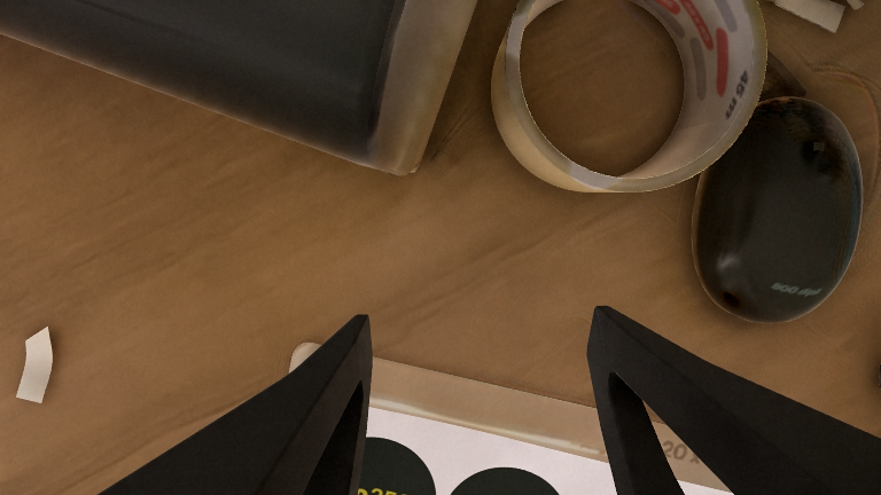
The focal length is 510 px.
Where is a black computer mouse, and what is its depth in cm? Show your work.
Position in the image: (779, 179)
Opposite edges: (777, 97), (777, 322)
Size in pixels = 322 - 97 = 225 px
Physical size ≈ 9.2 cm
Distance from the camera = focal length × physical size / size in pixels = 510 × 9.2 / 225 = 20.9 cm
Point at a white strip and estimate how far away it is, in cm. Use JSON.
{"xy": [32, 371], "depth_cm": 23.5}
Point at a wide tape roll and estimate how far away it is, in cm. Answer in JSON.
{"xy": [719, 50], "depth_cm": 19.3}
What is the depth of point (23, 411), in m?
0.24
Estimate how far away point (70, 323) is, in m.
0.23
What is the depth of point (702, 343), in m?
0.24
